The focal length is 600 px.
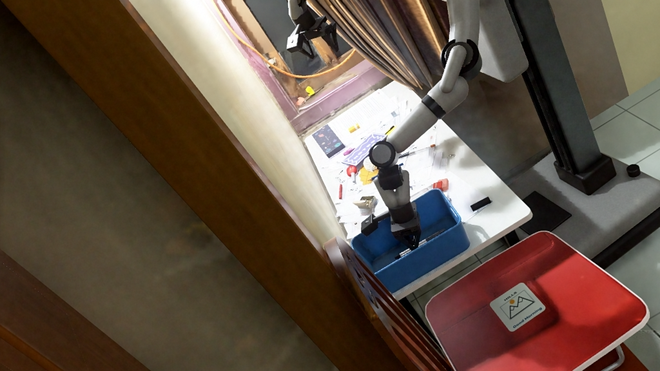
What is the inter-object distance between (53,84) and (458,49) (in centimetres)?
93.3

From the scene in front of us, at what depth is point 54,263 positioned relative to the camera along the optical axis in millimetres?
1621

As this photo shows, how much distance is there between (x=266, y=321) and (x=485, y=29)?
109.5 cm

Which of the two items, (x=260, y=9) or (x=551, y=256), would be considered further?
(x=260, y=9)

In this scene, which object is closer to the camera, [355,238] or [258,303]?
[355,238]

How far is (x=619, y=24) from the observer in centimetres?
241.3

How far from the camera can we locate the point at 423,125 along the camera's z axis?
138.3 centimetres

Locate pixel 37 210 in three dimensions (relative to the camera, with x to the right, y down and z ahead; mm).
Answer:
(-750, 65, 1536)

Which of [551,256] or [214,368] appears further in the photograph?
[214,368]

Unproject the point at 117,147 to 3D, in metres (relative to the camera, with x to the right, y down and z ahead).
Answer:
(-0.532, -0.095, 1.504)

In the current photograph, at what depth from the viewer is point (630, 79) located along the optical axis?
8.391ft

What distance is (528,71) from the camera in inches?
72.76

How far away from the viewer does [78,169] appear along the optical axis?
150.8cm

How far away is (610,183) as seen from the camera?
205.6cm

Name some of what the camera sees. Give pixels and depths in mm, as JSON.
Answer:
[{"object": "red tray", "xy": [530, 299], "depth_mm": 1389}, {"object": "purple notebook", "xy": [354, 156], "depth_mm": 2002}, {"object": "wooden chair", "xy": [396, 321], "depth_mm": 1262}, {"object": "dark patterned pencil case", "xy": [331, 146], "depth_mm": 2107}, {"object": "printed page", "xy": [375, 106], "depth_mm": 2193}]

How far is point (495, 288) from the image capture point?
146.0 centimetres

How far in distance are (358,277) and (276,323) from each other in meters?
0.827

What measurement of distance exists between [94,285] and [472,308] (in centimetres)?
103.2
